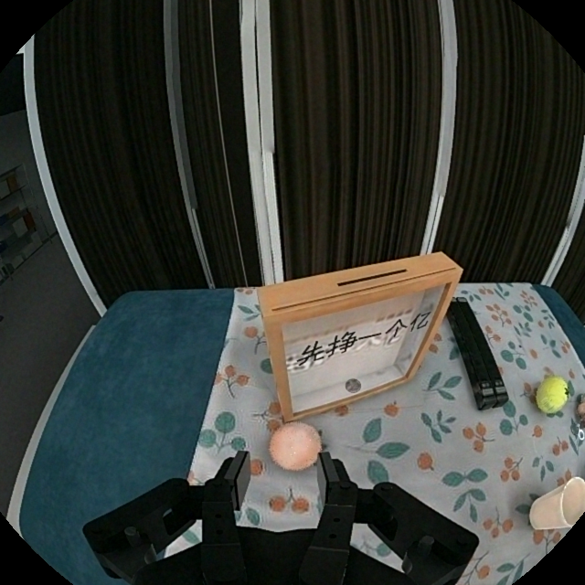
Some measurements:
Depth to the yellow green tennis ball at (549, 392), please. Report lengths in centimeters. Return JSON.
Answer: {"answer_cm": 24.2}
I want to know how far the black folded stand at (480, 357) is from the camera. Report lengths in centimeters. Return JSON.
Answer: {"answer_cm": 35.5}
From the camera, how far is pixel (183, 448)? Report lengths in centimeters. Return JSON.
Answer: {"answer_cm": 30.1}
What depth does the camera see the pale peach ball at (298, 441) at? Report lengths in centimeters. Return JSON.
Answer: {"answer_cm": 26.0}
How far off is pixel (439, 377) from whoever took this picture? Report lengths in centimeters. Return JSON.
Answer: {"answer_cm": 36.7}
